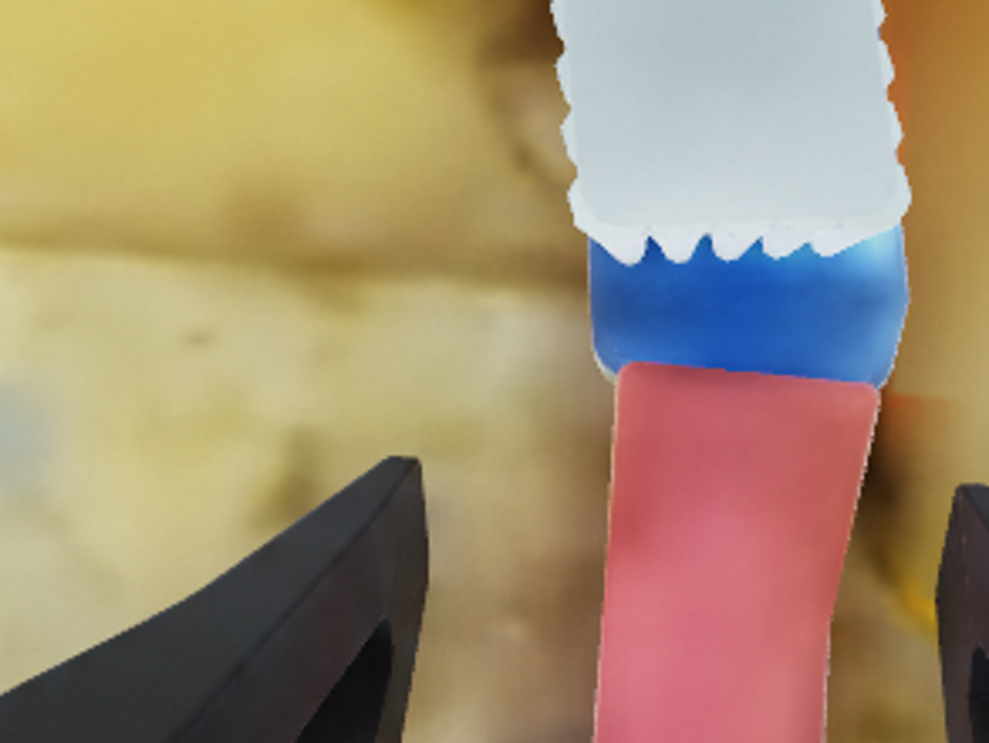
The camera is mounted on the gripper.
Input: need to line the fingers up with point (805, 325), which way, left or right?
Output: right
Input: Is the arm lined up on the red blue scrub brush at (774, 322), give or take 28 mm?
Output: yes
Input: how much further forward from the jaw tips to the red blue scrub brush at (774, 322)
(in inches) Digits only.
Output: 0.4
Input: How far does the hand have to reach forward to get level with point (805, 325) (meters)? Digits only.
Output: 0.010
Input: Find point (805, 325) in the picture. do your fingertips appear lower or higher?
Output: lower
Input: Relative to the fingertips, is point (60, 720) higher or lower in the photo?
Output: lower
